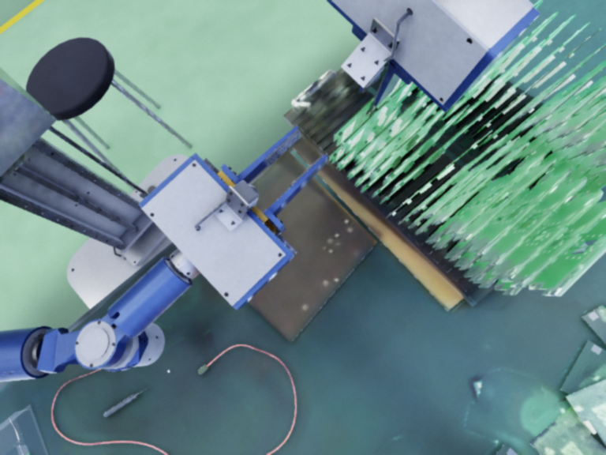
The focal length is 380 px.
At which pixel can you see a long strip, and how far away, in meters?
[414,259], 0.541 meters

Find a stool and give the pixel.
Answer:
(84, 72)

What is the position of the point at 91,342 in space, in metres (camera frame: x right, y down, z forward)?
(-0.222, 0.121, 0.398)

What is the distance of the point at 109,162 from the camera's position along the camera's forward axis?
146.3 cm

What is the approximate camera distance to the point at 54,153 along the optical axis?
756mm

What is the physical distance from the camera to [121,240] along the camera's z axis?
1.07 metres

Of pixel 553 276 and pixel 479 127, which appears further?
pixel 479 127

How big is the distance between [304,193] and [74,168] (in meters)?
0.53

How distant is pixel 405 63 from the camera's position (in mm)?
308

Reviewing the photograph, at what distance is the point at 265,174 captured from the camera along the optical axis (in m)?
0.64

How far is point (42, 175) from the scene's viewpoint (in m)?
0.80

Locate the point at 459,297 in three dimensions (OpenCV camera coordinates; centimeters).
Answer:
(21.2, 9.4, 51.2)

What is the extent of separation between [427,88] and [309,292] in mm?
337

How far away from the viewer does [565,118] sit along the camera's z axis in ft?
1.25

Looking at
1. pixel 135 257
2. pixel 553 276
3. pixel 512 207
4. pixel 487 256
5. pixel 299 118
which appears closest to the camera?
pixel 553 276

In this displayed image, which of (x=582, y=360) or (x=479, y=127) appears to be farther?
(x=479, y=127)

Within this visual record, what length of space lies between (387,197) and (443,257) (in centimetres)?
11.6

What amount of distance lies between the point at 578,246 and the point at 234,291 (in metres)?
0.35

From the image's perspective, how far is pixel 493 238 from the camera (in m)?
0.37
